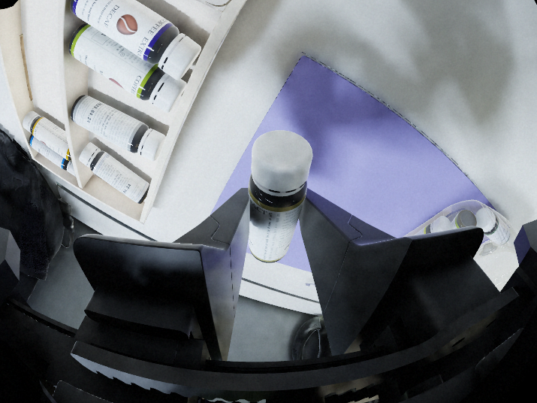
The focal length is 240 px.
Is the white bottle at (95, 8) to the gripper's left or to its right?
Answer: left
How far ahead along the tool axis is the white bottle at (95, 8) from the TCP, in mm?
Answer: 6
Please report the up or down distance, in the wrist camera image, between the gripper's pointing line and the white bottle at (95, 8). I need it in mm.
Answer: up 97
